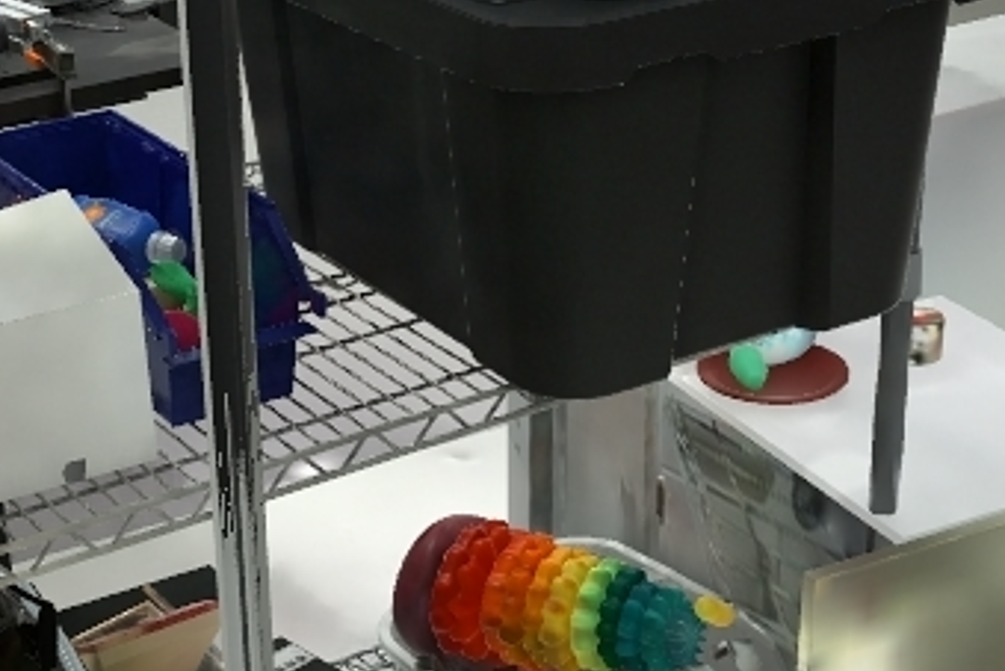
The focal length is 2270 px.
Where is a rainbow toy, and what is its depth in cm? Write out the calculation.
Location: (492, 601)
Opposite edges: (554, 667), (572, 550)
Span in pixels = sqrt((572 - 554)^2 + (667 - 550)^2) = 118 px
Actual span ≈ 11.3 cm
Distance = focal length * actual span / span in pixels = 2270 * 11.3 / 118 = 217.4 cm
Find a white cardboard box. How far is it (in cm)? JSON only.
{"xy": [22, 362], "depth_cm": 153.9}
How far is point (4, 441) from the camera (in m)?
1.557
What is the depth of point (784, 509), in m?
2.115
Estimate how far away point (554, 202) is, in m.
1.574
